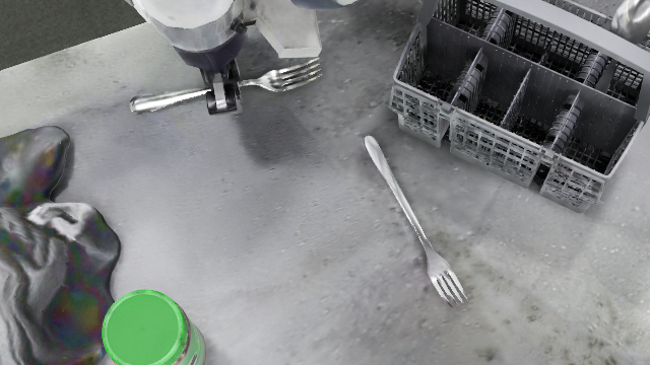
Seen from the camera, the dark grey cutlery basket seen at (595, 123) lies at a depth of one hundred eight centimetres.
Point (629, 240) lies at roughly one hundred ten centimetres from the camera.
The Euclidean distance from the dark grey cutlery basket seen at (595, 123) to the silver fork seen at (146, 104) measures forty-five centimetres.
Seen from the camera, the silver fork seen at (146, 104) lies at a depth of one hundred seventeen centimetres.
